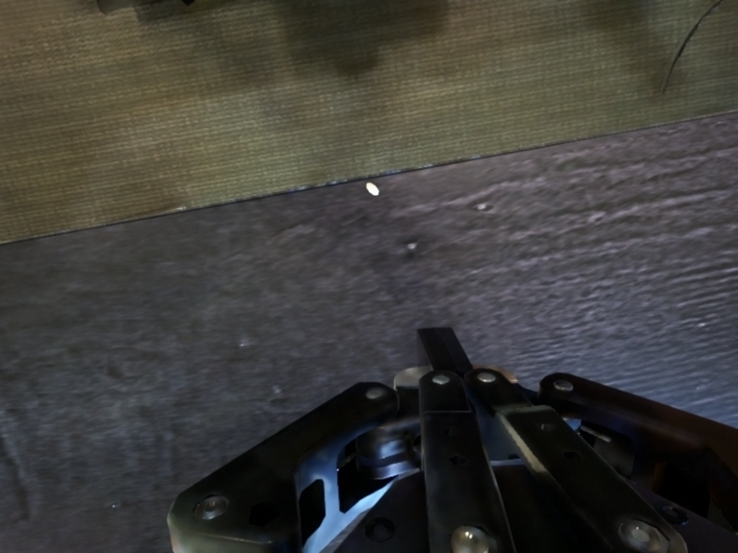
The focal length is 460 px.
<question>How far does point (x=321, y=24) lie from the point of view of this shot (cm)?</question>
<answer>81.7 cm, roughly.</answer>
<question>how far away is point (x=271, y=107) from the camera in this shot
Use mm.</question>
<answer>Close to 850 mm.</answer>
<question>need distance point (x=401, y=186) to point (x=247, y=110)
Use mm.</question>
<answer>The distance is about 760 mm.</answer>
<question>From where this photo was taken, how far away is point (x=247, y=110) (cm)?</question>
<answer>Looks like 85.0 cm.</answer>
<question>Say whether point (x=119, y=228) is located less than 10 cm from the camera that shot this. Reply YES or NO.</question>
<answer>NO</answer>
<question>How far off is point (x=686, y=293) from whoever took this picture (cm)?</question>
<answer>Estimated at 19.6 cm.</answer>
